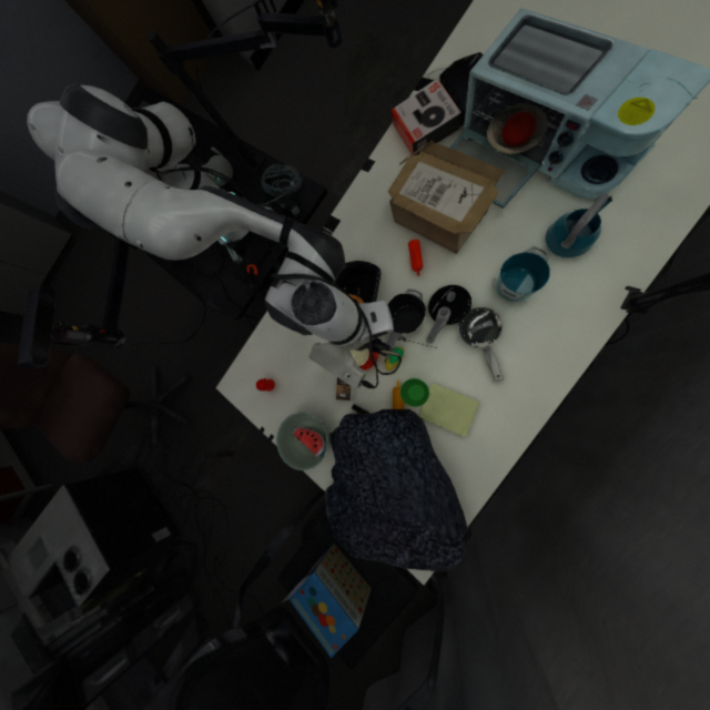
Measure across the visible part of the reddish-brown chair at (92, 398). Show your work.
Real span: about 54.1 cm
Opposite edges: (80, 463), (99, 363)
Span in the image = sqrt((99 - 80)^2 + (463 - 363)^2) = 102 px
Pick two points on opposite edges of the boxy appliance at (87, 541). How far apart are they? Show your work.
Real span: about 64.2 cm
Opposite edges: (57, 492), (114, 585)
Span in the image = sqrt((114 - 57)^2 + (585 - 492)^2) = 109 px
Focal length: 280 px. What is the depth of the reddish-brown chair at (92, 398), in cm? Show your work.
Depth = focal length * real span / span in the image = 280 * 54.1 / 102 = 148.5 cm
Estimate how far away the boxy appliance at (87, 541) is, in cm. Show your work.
Depth = focal length * real span / span in the image = 280 * 64.2 / 109 = 164.9 cm
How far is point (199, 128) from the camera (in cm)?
120.8
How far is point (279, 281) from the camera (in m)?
0.478
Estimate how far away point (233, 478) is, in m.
1.825
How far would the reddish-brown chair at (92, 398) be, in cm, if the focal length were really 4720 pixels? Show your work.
Depth = focal length * real span / span in the image = 4720 * 54.1 / 102 = 2503.5 cm
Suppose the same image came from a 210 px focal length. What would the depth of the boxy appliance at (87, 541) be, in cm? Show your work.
Depth = focal length * real span / span in the image = 210 * 64.2 / 109 = 123.7 cm
